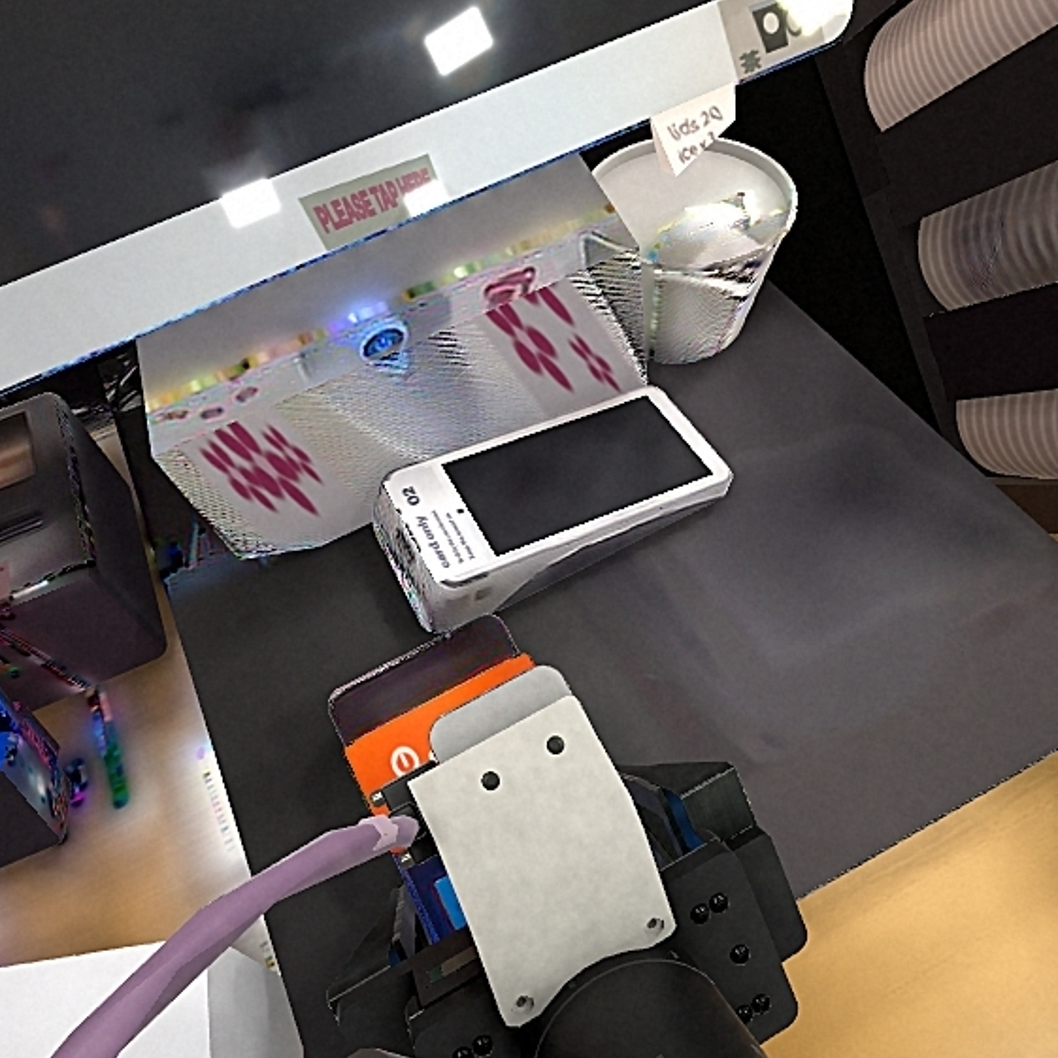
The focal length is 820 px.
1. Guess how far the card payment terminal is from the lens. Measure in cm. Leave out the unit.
41.1
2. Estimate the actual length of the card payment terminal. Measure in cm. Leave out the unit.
17.5
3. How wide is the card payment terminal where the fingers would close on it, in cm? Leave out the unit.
8.1
